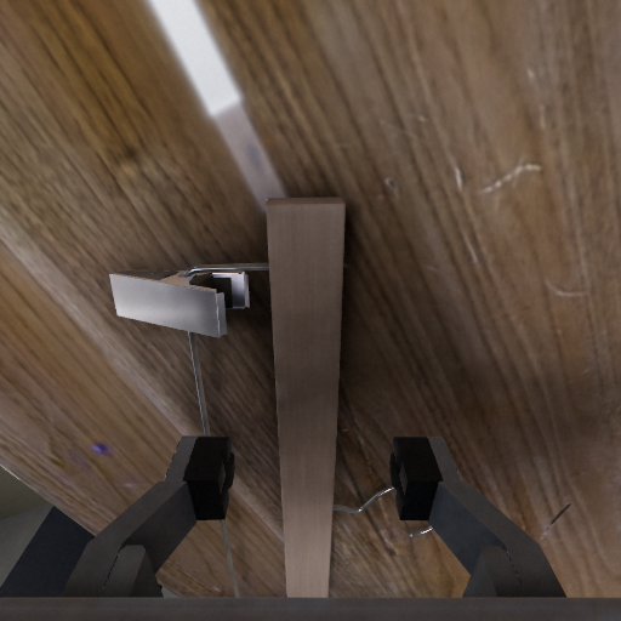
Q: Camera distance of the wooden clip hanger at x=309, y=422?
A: About 17.4 centimetres.
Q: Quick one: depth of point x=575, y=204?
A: About 13.9 centimetres.
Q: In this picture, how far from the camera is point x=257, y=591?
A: About 27.6 centimetres.
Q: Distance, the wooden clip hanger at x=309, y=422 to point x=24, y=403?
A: About 14.5 centimetres.
